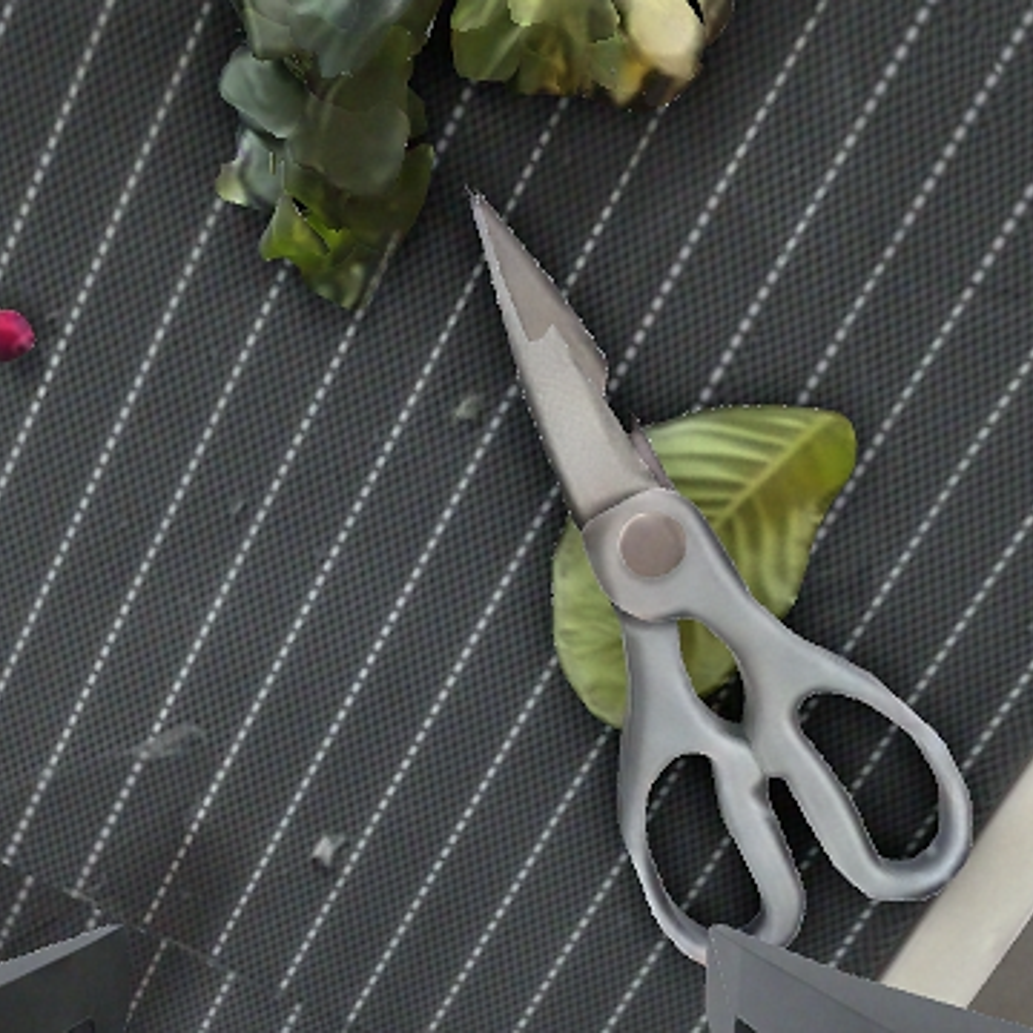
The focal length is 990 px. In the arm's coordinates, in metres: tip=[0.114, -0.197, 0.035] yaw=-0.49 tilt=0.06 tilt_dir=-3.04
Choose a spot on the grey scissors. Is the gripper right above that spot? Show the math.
Grey scissors: at (681, 569)
Spot straight below the gripper: (450, 721)
Error right in the image ~ 0.053 m
Error up in the image ~ 0.044 m
Image right, in the arm's axes = (cos(yaw), sin(yaw)) = (cos(-0.49), sin(-0.49)) = (0.882, -0.471)
Image up, in the arm's axes = (-sin(yaw), cos(yaw)) = (0.471, 0.882)
Move = error right * image right + error up * image up = 0.053 * (0.882, -0.471) + 0.044 * (0.471, 0.882) = (0.067, 0.014) m
Target = tip + move = (0.114, -0.197) + (0.067, 0.014) = (0.181, -0.183) m
Distance to move = sqrt(0.067**2 + 0.014**2) = 0.068 m
Lined up (within 0.02 m)? 0.068 >= 0.02, so no
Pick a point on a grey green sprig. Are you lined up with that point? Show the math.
Grey green sprig: at (311, 116)
Spot straight below the gripper: (450, 721)
Error right in the image ~ -0.028 m
Error up in the image ~ 0.140 m
Image right, in the arm's axes = (cos(yaw), sin(yaw)) = (cos(-0.49), sin(-0.49)) = (0.882, -0.471)
Image up, in the arm's axes = (-sin(yaw), cos(yaw)) = (0.471, 0.882)
Move = error right * image right + error up * image up = -0.028 * (0.882, -0.471) + 0.140 * (0.471, 0.882) = (0.041, 0.137) m
Target = tip + move = (0.114, -0.197) + (0.041, 0.137) = (0.155, -0.060) m
Distance to move = sqrt(0.041**2 + 0.137**2) = 0.143 m
Lined up (within 0.02 m)? 0.143 >= 0.02, so no
